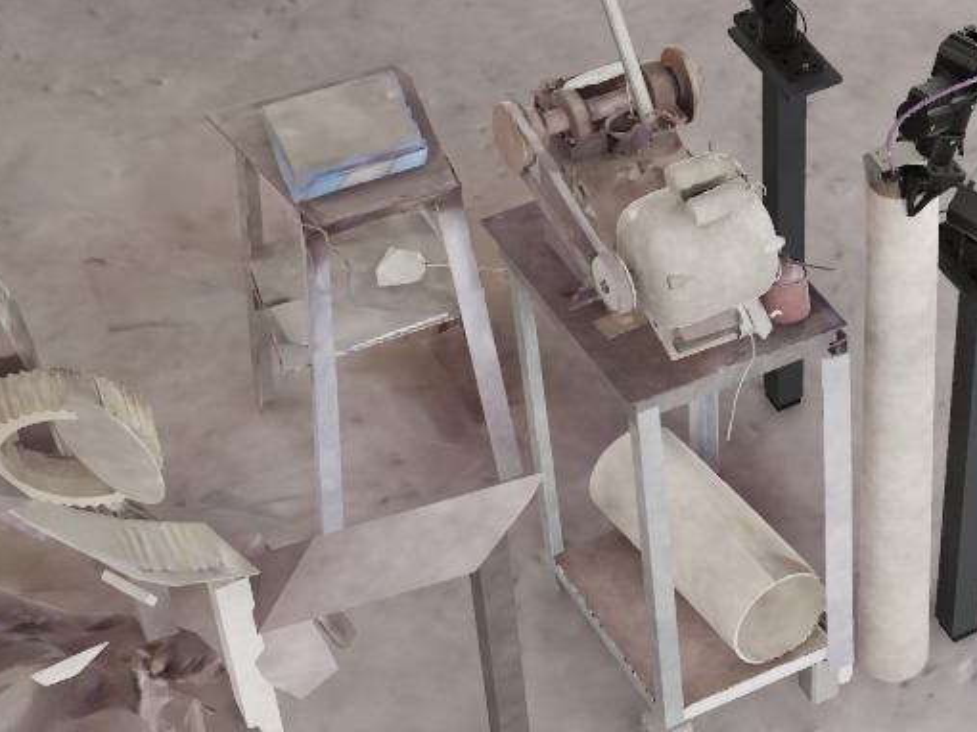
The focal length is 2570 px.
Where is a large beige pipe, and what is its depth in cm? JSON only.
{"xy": [907, 251], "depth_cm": 375.9}
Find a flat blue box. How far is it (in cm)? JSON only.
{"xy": [315, 150], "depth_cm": 427.2}
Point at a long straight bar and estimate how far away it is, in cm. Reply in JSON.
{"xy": [623, 41], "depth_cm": 371.0}
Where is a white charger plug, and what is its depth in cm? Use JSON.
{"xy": [393, 259], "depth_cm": 452.8}
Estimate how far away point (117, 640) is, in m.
3.904
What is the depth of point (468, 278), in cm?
444.8
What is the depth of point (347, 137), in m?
4.288
